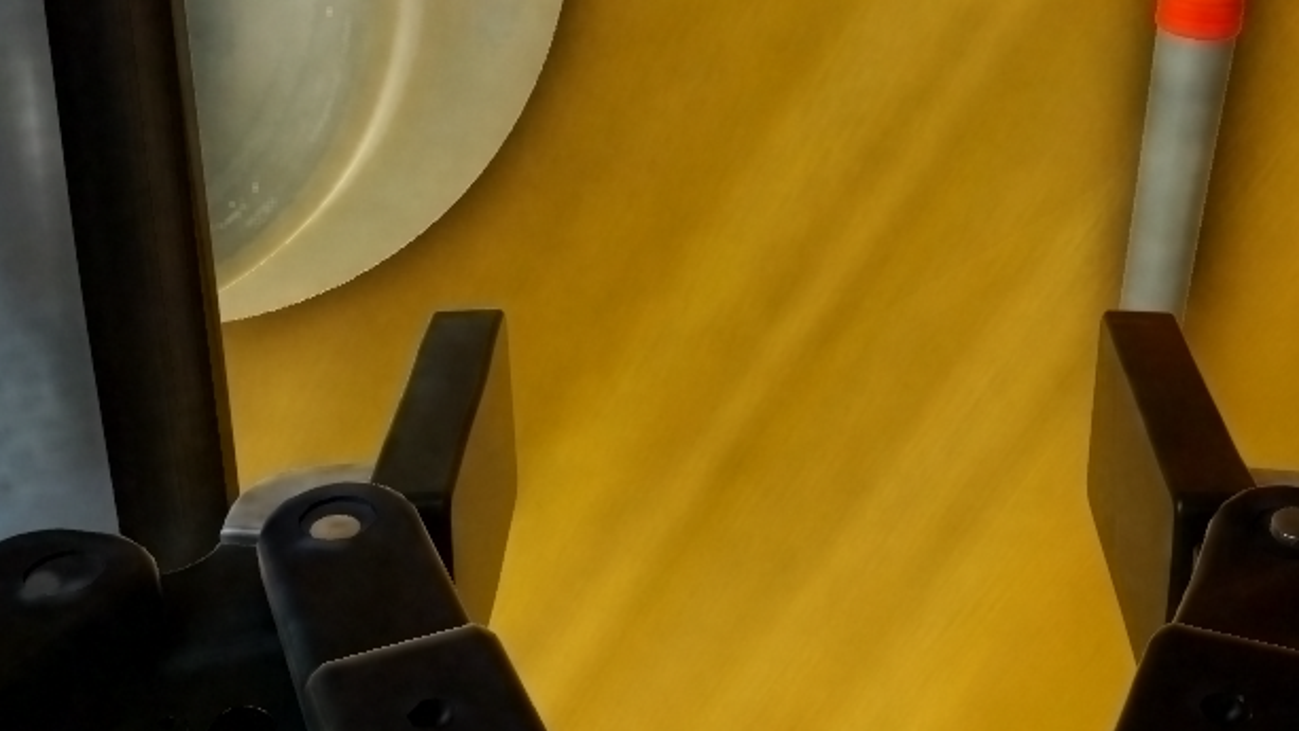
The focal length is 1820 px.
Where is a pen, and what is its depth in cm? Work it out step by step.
Position in the image: (1200, 85)
Edges: (1142, 146), (1214, 156)
Size in pixels = √((1214 − 1142)² + (156 − 146)²) = 73 px
Actual size ≈ 1.1 cm
Depth = focal length × actual size / size in pixels = 1820 × 1.1 / 73 = 27.4 cm
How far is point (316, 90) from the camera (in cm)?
22.0
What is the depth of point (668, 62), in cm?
27.5
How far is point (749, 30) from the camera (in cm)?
27.3
